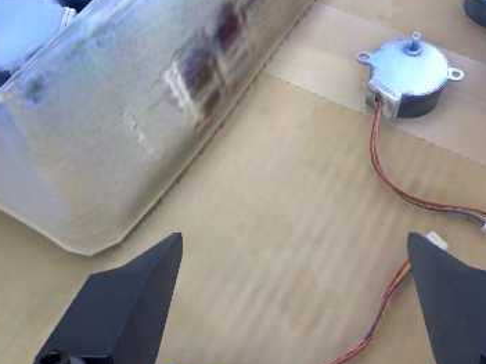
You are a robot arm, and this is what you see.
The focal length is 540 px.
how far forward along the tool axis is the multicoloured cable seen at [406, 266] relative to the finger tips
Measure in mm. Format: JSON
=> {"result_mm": 50}
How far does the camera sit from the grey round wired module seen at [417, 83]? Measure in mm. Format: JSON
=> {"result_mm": 248}
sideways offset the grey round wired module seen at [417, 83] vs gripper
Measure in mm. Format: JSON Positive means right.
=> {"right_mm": 57}
